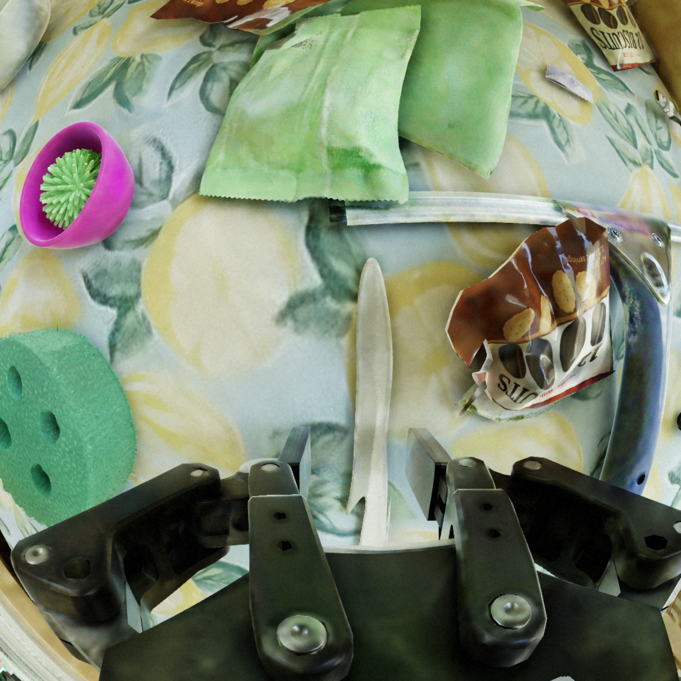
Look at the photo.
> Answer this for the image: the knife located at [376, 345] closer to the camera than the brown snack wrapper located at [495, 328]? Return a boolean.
false
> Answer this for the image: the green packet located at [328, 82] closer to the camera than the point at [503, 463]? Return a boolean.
true
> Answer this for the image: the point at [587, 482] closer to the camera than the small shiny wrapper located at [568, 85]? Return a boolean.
true
